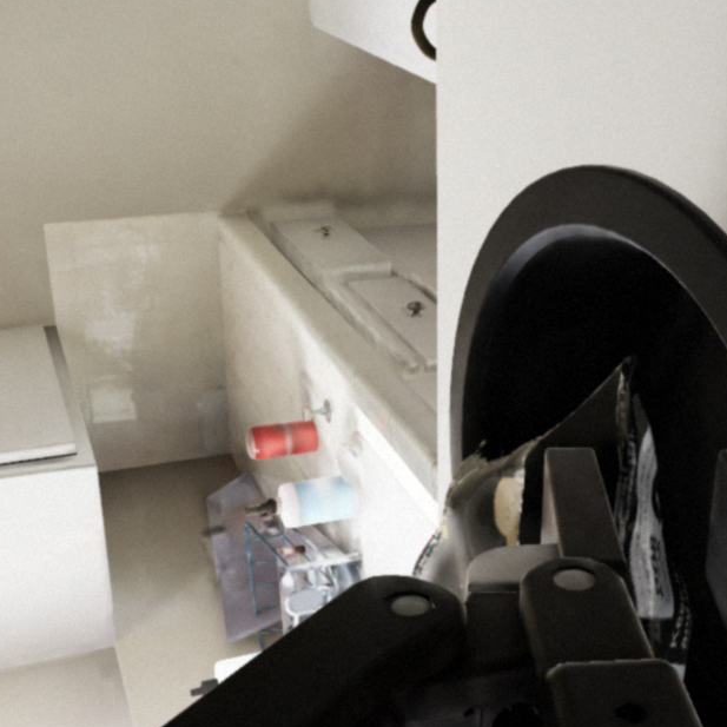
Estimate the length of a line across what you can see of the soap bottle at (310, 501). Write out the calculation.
Actual span ≈ 17.6 cm
Endpoints: (244, 513), (360, 493)
Span in pixels = √((360 - 244)² + (513 - 493)²) = 118 px
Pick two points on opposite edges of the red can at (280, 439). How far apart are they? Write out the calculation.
Actual span ≈ 12.0 cm
Endpoints: (246, 444), (318, 434)
Span in pixels = √((318 - 246)² + (444 - 434)²) = 73 px
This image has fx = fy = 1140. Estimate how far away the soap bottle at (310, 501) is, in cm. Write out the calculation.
Depth = focal length × actual span / span in pixels = 1140 × 17.6 / 118 = 170.0 cm
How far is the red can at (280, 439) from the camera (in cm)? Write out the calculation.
Depth = focal length × actual span / span in pixels = 1140 × 12.0 / 73 = 187.4 cm
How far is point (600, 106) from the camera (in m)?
0.353
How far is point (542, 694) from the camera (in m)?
0.109
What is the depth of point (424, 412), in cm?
154.4
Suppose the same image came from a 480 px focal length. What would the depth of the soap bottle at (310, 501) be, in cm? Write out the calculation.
Depth = focal length × actual span / span in pixels = 480 × 17.6 / 118 = 71.6 cm
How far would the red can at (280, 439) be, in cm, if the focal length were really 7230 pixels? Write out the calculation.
Depth = focal length × actual span / span in pixels = 7230 × 12.0 / 73 = 1188.5 cm
